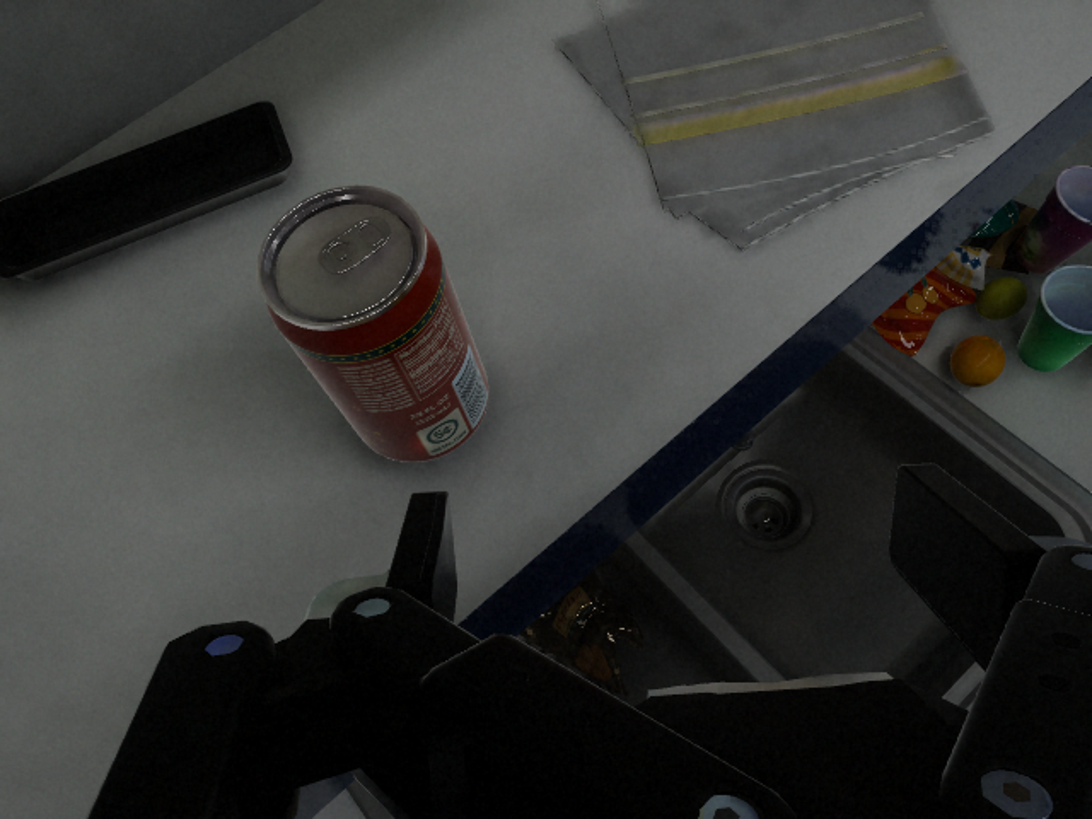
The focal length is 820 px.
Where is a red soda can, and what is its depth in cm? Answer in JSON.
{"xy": [396, 352], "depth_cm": 25.7}
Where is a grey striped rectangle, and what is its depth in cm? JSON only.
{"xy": [724, 128], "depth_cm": 39.3}
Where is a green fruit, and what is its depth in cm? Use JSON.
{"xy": [1000, 294], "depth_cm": 100.7}
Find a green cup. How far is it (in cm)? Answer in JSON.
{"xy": [1041, 348], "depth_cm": 96.7}
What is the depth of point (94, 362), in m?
0.38
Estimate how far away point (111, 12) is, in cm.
40.4
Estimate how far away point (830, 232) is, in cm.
36.2
